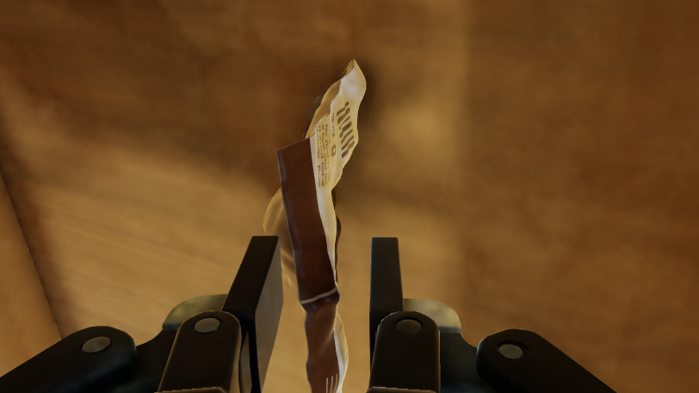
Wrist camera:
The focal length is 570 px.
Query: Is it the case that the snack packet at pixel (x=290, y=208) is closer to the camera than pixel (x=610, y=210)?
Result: Yep.
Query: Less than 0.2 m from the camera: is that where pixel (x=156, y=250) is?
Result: Nope.
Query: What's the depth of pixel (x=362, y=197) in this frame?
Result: About 0.216 m.
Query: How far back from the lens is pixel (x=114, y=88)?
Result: 0.258 m or so.
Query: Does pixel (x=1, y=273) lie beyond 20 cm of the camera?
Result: Yep.
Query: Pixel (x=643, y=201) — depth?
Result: Close to 0.166 m.
